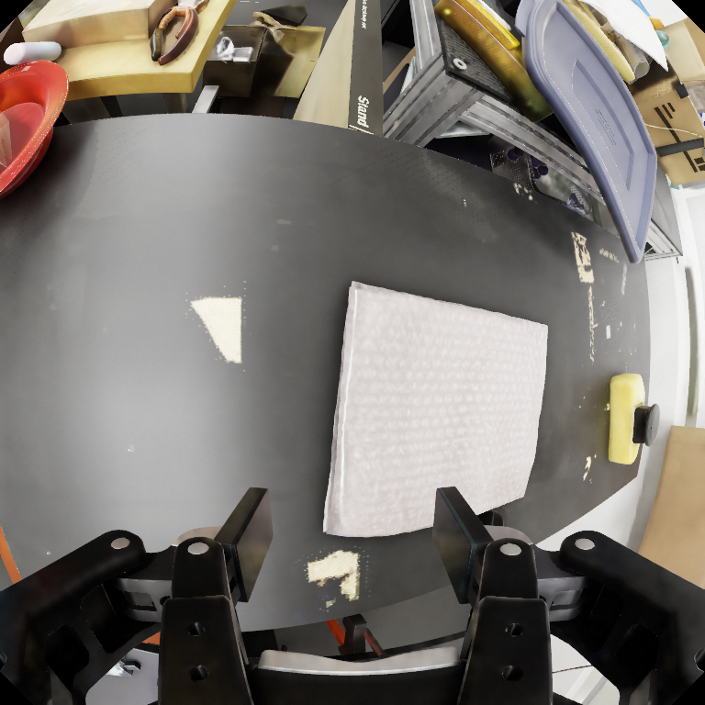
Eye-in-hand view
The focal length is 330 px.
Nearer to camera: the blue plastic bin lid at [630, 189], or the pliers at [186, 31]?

The pliers.

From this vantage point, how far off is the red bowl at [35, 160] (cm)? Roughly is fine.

Roughly 15 cm.

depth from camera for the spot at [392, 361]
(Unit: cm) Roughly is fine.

Roughly 26 cm.

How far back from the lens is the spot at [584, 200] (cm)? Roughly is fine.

Roughly 45 cm.

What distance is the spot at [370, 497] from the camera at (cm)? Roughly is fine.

Roughly 25 cm.

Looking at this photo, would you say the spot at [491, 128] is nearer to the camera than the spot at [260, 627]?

No.

